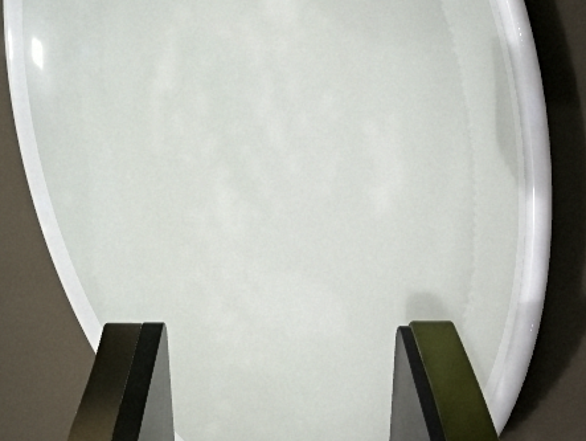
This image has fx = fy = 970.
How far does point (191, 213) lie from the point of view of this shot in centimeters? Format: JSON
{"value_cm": 28.0}
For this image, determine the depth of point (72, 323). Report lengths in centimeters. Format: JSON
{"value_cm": 38.1}
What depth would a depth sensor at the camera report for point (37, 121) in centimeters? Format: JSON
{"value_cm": 30.5}
